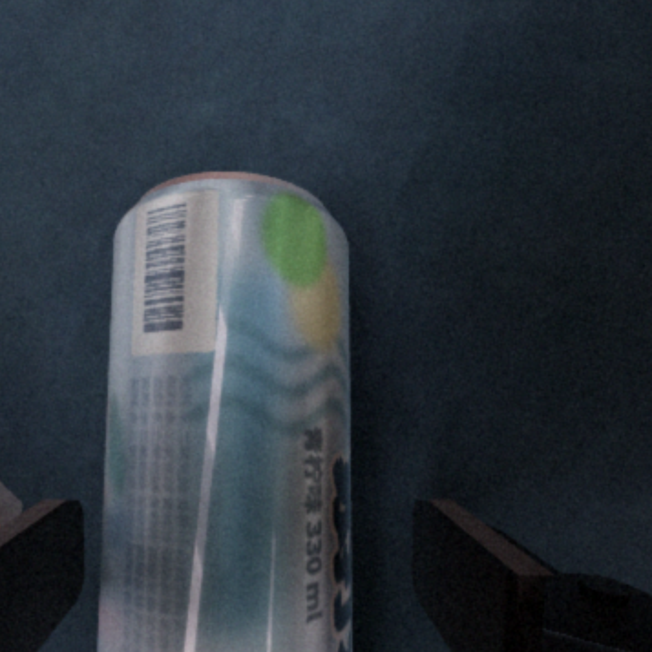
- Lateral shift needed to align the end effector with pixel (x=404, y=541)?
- 4.3 centimetres to the right
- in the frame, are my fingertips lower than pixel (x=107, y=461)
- yes
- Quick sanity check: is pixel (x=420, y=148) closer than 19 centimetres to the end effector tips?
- yes
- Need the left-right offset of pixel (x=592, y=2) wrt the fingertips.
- 9.6 centimetres to the right
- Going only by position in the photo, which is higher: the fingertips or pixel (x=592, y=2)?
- pixel (x=592, y=2)
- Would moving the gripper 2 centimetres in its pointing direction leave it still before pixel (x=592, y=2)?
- yes
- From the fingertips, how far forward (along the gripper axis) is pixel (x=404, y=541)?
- 2.3 centimetres
